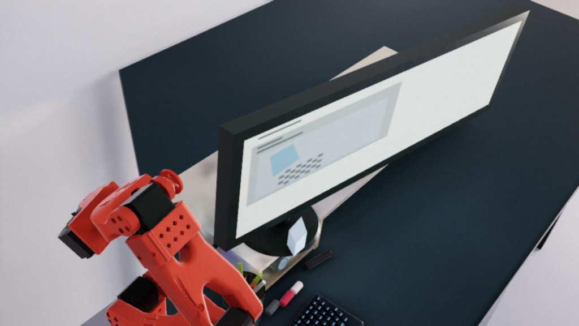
Give the 3D distance separating the dark rod @ (314,262) and the spot at (167,304). Reply in plain English. -> Measured point to point, the dark rod @ (314,262) and the spot at (167,304) are 0.221 metres apart.
What depth would a depth sensor at the camera report for the dark rod @ (314,262)? Reply in plain English. -> Looking through the camera, the dark rod @ (314,262) is about 0.897 metres away.
What's the camera's distance to the spot at (262,23)? Reply in plain English. -> By my estimate, the spot at (262,23) is 1.434 metres from the camera.
So how far is the spot at (359,223) from the spot at (406,207)? Reply in plain English. -> The spot at (359,223) and the spot at (406,207) are 0.094 metres apart.
What's the camera's distance to the spot at (289,29)? Reply in plain English. -> The camera sees the spot at (289,29) at a depth of 1.424 metres.
